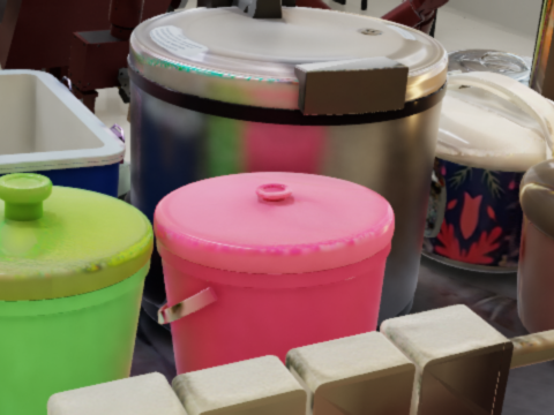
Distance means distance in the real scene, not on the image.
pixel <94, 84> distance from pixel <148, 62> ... 350 mm
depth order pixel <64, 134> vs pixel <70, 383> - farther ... pixel <64, 134>
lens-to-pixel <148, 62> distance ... 968 mm
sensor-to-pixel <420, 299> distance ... 1209 mm
